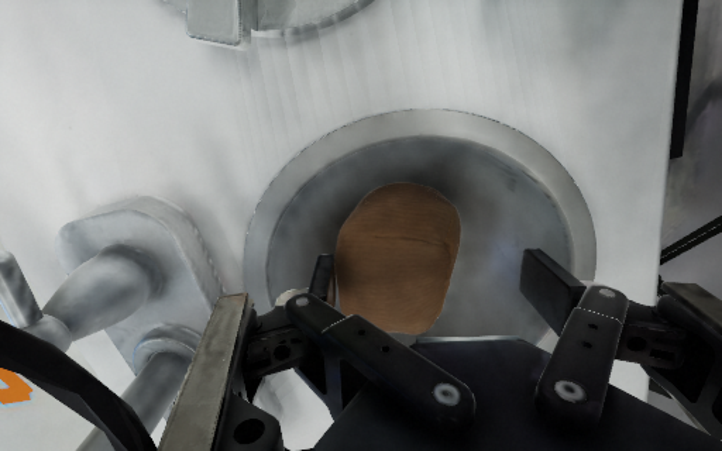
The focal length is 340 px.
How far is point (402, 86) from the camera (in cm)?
13.2
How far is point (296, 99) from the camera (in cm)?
13.5
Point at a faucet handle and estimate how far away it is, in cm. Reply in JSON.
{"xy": [133, 272], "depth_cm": 13.9}
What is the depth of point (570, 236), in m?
0.15
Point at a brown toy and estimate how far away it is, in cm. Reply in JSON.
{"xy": [395, 268], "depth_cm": 14.7}
